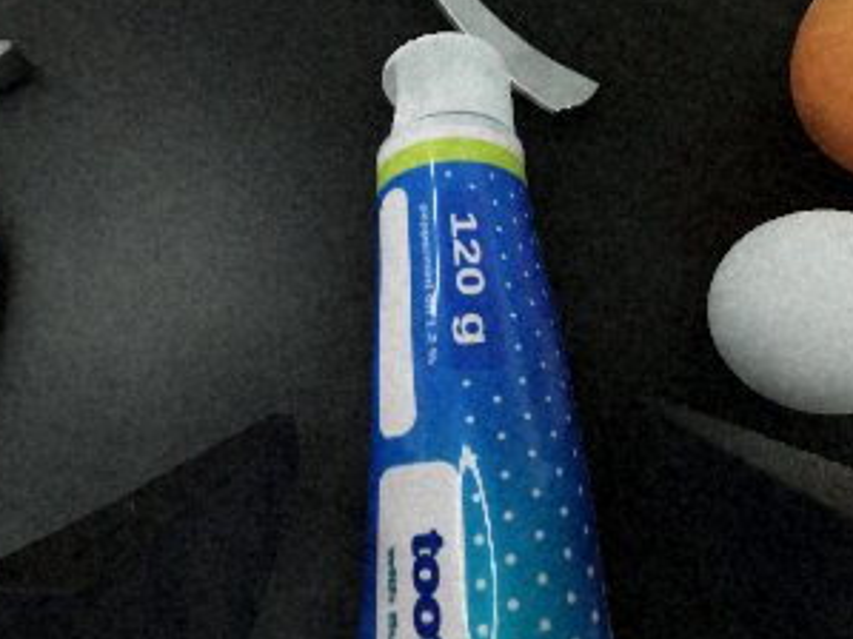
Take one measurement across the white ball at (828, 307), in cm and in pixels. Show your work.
Actual size ~ 3.7 cm
Opposite edges: (828, 211), (828, 412)
Size in the image = 412 - 211 = 201 px
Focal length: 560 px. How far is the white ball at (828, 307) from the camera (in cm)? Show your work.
Depth = focal length * actual size / size in the image = 560 * 3.7 / 201 = 10.3 cm
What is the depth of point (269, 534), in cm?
8.6
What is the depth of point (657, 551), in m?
0.11
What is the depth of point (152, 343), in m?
0.13
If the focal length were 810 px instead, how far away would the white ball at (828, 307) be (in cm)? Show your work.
Depth = focal length * actual size / size in the image = 810 * 3.7 / 201 = 14.9 cm
